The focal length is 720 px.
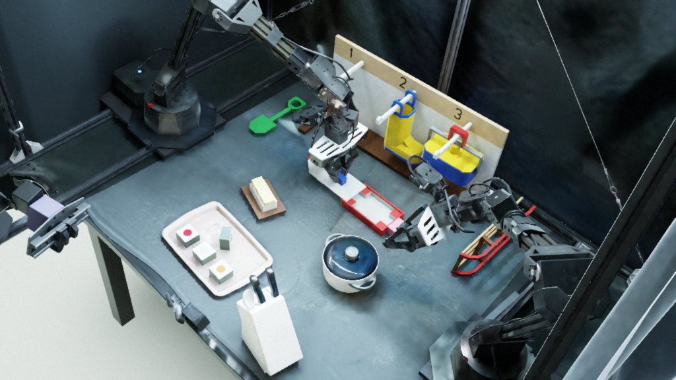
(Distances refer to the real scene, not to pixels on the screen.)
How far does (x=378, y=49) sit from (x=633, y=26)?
0.655m

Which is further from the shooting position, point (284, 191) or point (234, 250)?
point (284, 191)

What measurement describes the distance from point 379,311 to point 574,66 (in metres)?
0.619

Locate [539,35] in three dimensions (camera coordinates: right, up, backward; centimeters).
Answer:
(39.9, 30.6, -142.5)

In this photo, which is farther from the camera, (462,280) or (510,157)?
(510,157)

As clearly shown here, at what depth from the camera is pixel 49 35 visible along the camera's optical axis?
152.3 centimetres

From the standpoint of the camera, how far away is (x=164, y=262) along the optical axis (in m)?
1.502

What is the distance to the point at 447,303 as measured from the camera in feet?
4.896

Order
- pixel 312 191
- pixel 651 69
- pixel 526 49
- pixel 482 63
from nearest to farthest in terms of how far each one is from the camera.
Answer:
pixel 651 69, pixel 526 49, pixel 482 63, pixel 312 191

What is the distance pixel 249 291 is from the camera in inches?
51.02

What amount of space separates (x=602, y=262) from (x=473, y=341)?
2.399 ft

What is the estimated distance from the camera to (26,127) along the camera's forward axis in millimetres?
1628

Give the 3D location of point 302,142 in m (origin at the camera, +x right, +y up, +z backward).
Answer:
(-0.088, 0.116, -1.770)

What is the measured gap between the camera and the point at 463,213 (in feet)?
4.317

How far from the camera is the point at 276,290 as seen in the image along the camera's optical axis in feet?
4.301

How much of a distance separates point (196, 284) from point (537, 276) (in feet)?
2.433

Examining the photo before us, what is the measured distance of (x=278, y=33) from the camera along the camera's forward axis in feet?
4.779

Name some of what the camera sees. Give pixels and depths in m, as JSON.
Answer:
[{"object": "knife block", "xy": [278, 338], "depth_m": 1.321}, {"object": "dark blue pot lid", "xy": [357, 264], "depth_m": 1.459}]
